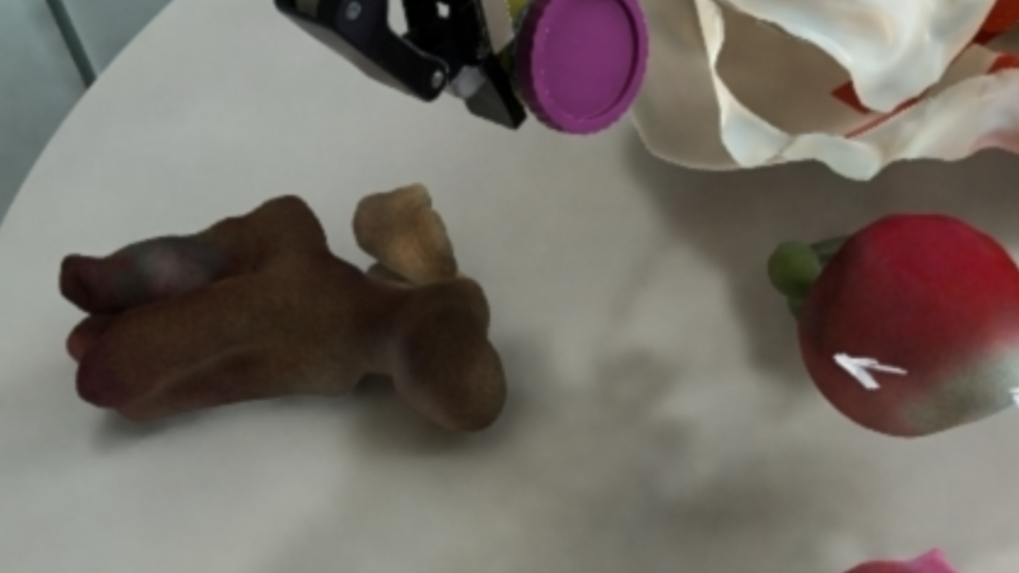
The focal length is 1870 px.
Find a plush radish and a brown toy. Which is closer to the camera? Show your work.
Plush radish: at (930, 354), depth ≈ 62.2 cm
Brown toy: at (166, 337), depth ≈ 78.6 cm
Compare the depths: 62.2 < 78.6
Closer: plush radish
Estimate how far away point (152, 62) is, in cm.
107.7
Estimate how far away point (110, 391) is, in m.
0.782
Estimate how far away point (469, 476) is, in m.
0.749
